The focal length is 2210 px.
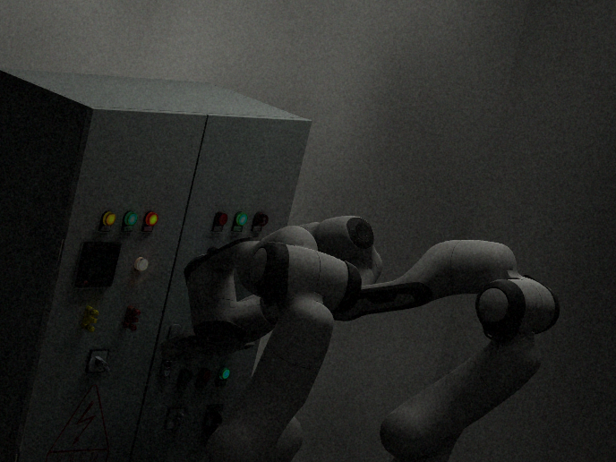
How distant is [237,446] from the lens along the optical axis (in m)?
4.057

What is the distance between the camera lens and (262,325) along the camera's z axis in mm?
4490

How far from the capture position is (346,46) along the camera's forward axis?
5.895m

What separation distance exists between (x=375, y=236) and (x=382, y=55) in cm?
53.9

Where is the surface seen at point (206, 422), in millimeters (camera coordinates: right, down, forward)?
(-223, 419, 4852)

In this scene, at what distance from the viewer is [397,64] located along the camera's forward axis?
6.070 metres

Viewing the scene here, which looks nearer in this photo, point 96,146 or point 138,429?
point 96,146

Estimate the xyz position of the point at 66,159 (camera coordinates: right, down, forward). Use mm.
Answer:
(-479, -141, 4388)

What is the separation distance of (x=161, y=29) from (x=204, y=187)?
869 millimetres

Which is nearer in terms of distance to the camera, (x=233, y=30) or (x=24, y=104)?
(x=24, y=104)

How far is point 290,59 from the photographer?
5754 millimetres

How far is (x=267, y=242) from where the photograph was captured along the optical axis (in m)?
4.237

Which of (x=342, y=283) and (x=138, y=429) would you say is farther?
(x=138, y=429)

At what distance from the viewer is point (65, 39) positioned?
16.978 ft

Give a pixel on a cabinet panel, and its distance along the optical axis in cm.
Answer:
[86, 363], 453.7 cm

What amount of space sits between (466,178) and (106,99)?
2167 millimetres

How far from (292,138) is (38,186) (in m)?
0.619

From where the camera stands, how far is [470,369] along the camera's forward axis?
4.437 meters
